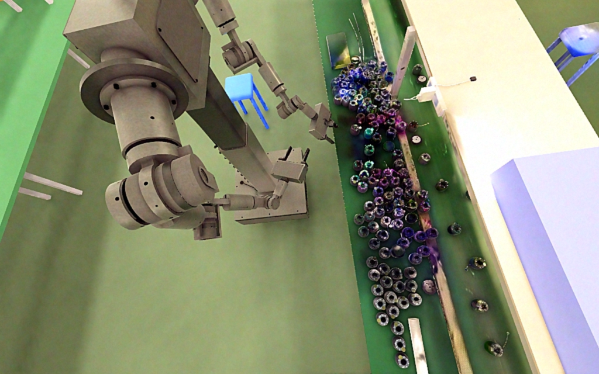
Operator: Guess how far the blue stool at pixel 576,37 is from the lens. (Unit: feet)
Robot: Its depth is about 5.6 feet.
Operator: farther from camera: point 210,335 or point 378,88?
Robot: The more distant is point 210,335.
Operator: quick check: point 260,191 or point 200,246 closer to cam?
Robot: Looks like point 260,191.
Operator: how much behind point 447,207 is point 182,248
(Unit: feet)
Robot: By about 3.1 feet.
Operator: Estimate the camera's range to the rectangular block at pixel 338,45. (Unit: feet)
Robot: Roughly 5.5 feet from the viewpoint.
